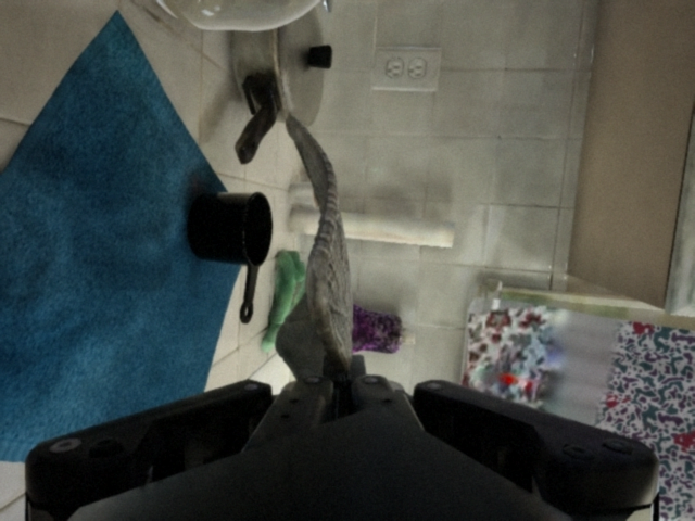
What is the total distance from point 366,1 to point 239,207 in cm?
54.2

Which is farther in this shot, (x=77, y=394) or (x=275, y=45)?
(x=275, y=45)

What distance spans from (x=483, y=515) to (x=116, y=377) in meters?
0.358

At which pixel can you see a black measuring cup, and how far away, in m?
(230, 239), 0.384 m

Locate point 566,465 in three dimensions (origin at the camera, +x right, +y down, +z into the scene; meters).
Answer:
(0.041, 0.038, 0.076)

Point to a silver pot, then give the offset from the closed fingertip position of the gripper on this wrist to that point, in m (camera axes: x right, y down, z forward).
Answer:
(257,80), offset (-0.098, -0.248, 0.280)

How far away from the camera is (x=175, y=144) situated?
371 millimetres

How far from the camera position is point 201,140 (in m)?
0.416

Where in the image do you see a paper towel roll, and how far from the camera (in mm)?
[371,225], 682 mm

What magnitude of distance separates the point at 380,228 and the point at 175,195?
370mm

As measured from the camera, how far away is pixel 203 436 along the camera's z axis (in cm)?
11.2

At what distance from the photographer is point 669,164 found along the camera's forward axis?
431mm

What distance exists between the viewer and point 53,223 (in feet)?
0.832

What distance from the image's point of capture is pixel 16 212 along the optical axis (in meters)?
0.229

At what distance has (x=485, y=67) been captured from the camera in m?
0.693

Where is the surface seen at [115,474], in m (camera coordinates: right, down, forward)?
(-0.043, 0.040, 0.076)

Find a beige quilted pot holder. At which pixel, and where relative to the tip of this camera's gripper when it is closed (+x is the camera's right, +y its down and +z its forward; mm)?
(316, 339), offset (-21, 8, 128)

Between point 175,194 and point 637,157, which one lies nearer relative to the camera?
point 175,194

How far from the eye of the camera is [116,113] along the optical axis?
298 mm

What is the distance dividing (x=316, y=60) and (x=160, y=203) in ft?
0.916

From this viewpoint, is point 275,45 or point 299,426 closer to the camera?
point 299,426
